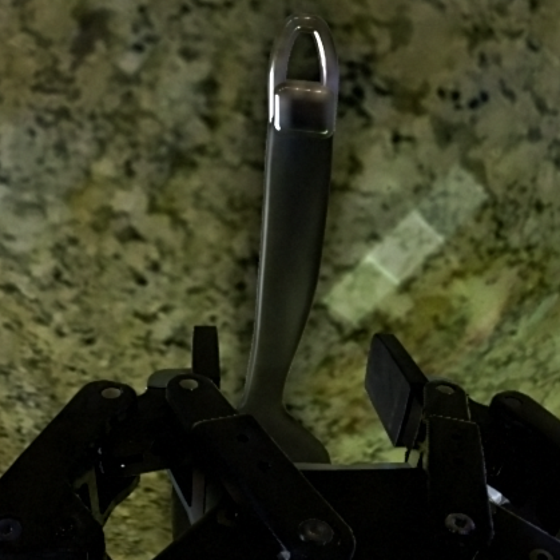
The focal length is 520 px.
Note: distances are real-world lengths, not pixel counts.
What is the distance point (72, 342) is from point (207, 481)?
0.15 m

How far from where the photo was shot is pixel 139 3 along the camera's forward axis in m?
0.15

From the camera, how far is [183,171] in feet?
0.61

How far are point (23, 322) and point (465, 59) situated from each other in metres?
0.21

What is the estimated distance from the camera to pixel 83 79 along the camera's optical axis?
6.36 inches

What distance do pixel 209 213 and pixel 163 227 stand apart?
19 millimetres

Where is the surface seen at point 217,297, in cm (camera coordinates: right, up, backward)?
(-2.6, -0.7, -21.5)

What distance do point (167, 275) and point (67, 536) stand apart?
0.15 metres

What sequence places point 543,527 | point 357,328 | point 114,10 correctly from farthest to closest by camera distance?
1. point 357,328
2. point 114,10
3. point 543,527

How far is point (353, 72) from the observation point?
0.566 feet

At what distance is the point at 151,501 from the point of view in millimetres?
289

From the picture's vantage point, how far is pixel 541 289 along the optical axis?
233 millimetres

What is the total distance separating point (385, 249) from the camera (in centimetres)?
21.2

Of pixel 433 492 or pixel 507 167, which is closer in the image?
pixel 433 492

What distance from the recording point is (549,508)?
112 millimetres

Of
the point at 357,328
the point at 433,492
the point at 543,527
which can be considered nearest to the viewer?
the point at 433,492

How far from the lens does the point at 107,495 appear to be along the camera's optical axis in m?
0.11

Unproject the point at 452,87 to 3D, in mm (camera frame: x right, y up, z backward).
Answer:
(66, 72, -178)

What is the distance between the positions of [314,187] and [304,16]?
58mm

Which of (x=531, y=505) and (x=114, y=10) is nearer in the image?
(x=531, y=505)

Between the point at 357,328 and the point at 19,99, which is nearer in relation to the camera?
the point at 19,99

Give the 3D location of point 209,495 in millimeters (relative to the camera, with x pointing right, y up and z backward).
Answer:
(-14, -44, -99)

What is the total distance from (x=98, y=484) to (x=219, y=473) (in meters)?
0.04
